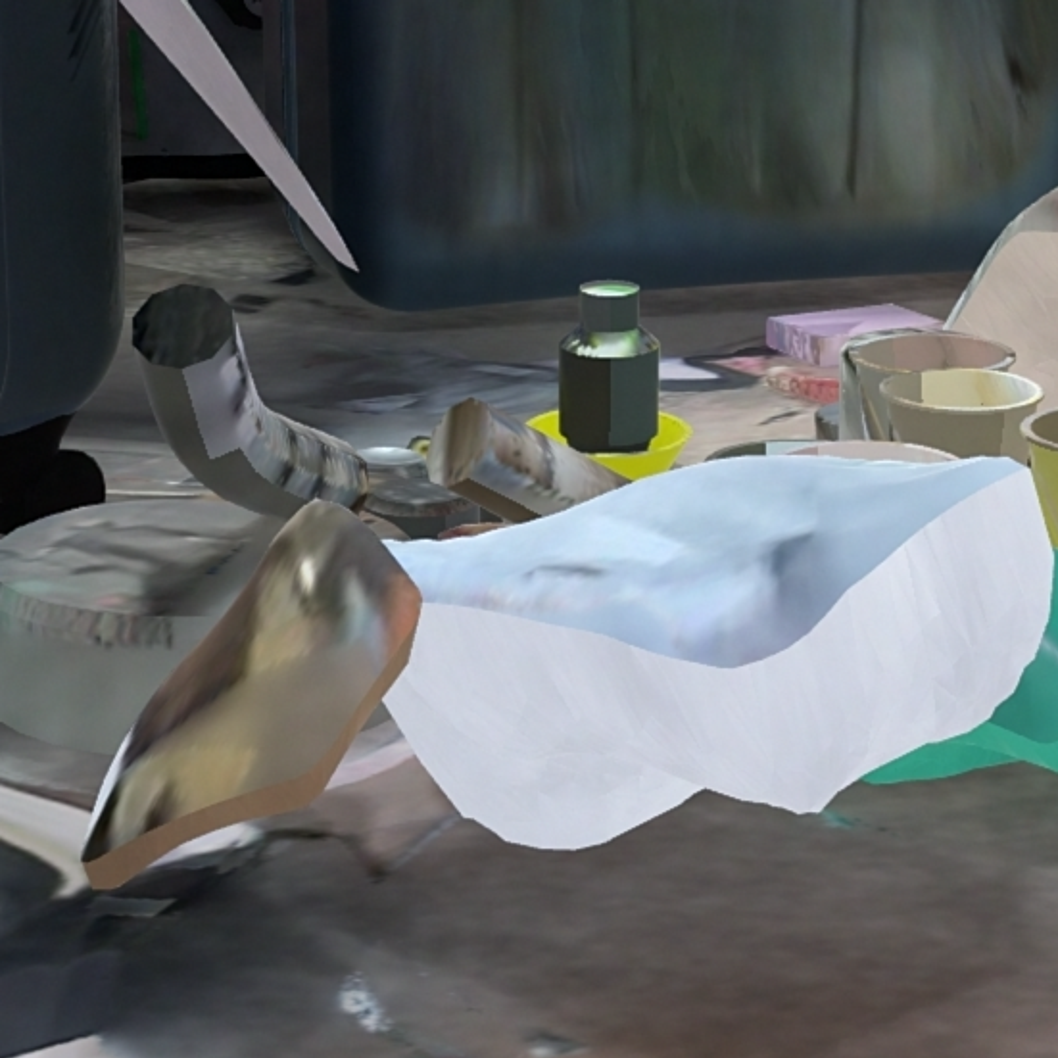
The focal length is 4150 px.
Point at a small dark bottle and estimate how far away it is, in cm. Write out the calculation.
Pixel: (619, 404)
Edge pixels: (559, 366), (658, 366)
Apparent span = 658 - 559 = 99 px
Real span: about 5.2 cm
Depth = focal length * real span / apparent span = 4150 * 5.2 / 99 = 218.0 cm
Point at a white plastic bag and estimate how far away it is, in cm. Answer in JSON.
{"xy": [534, 628], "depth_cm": 152.7}
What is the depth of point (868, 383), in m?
2.06
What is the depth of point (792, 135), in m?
2.51
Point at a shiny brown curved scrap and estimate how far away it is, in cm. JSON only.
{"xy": [298, 626], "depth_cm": 153.0}
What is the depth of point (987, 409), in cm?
194.8
